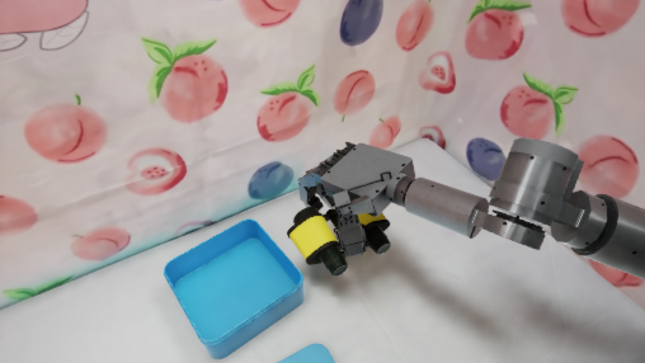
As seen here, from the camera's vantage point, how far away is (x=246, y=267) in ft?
2.494

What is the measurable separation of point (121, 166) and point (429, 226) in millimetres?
578

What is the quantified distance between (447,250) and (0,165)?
2.381 ft

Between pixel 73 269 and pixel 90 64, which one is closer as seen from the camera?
pixel 90 64

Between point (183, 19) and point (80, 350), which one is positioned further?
point (80, 350)

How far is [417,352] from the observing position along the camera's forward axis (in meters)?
0.637

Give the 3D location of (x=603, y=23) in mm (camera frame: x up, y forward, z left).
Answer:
(220, 559, -391)

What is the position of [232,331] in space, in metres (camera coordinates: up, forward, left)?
(-0.230, 0.615, 0.137)

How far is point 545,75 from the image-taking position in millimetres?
669

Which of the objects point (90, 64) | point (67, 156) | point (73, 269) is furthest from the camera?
point (73, 269)

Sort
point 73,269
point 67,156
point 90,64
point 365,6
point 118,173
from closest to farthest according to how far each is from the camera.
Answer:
1. point 90,64
2. point 67,156
3. point 118,173
4. point 365,6
5. point 73,269

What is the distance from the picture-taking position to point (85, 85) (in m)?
0.526

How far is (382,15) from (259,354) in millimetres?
612

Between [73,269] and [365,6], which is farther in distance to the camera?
[73,269]

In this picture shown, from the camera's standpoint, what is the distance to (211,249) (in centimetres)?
75.5

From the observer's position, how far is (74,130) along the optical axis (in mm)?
554

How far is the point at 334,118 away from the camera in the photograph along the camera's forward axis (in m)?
0.806

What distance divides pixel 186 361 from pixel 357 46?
0.603 m

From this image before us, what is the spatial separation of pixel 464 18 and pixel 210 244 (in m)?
0.636

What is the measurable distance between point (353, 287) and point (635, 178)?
1.564 feet

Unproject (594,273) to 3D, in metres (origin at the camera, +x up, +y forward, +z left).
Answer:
(-0.167, 0.729, -0.493)

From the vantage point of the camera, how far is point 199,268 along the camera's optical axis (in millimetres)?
762

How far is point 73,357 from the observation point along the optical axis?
0.650 m
